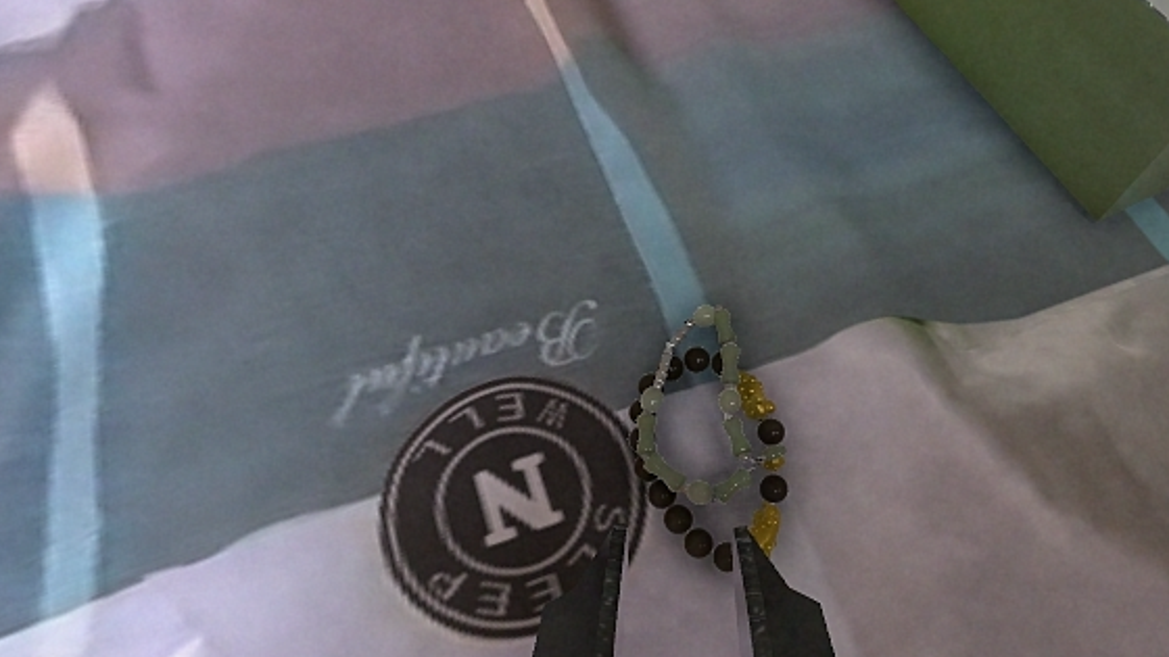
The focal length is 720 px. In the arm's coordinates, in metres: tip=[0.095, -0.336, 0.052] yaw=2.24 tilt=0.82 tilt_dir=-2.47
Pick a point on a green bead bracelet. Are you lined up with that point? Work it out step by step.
Green bead bracelet: at (735, 432)
Where the gripper would land if it went straight down: (676, 572)
Gap right in the image ≈ 0.019 m
Gap up in the image ≈ 0.041 m
Image right, in the arm's axes = (cos(yaw), sin(yaw)) = (cos(2.24), sin(2.24)) = (-0.620, 0.784)
Image up, in the arm's axes = (-sin(yaw), cos(yaw)) = (-0.784, -0.620)
Move = gap right × image right + gap up × image up = 0.019 × (-0.620, 0.784) + 0.041 × (-0.784, -0.620) = (-0.044, -0.011) m
Goal = tip + move = (0.095, -0.336) + (-0.044, -0.011) = (0.051, -0.347) m
Distance to move = √((-0.044)² + (-0.011)²) = 0.045 m
Lined up (within 0.02 m)? 0.045 ≥ 0.02, so no
